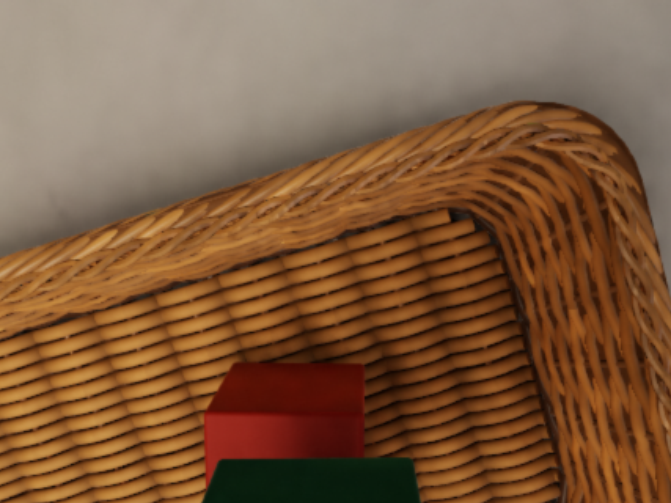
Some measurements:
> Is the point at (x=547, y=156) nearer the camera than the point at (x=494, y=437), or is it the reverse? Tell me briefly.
The nearer one is the point at (x=547, y=156).
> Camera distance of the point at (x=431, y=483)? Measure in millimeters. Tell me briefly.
Looks like 275 millimeters.
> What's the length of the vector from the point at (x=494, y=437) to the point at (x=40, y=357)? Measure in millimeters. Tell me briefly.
Around 175 millimeters, point to point.
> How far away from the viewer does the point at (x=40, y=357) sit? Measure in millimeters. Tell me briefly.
Close to 274 millimeters.
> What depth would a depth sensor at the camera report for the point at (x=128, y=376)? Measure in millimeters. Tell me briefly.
I'd estimate 272 millimeters.
